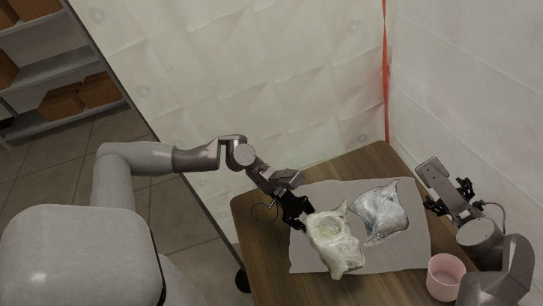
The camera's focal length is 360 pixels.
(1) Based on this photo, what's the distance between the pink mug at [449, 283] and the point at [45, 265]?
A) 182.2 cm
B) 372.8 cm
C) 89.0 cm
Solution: C) 89.0 cm
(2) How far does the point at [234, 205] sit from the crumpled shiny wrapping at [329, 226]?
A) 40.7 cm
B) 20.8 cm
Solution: A) 40.7 cm
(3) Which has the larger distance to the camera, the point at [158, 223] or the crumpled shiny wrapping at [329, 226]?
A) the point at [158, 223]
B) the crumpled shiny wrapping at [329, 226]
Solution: A) the point at [158, 223]
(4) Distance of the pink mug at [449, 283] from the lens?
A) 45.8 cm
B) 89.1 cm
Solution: B) 89.1 cm
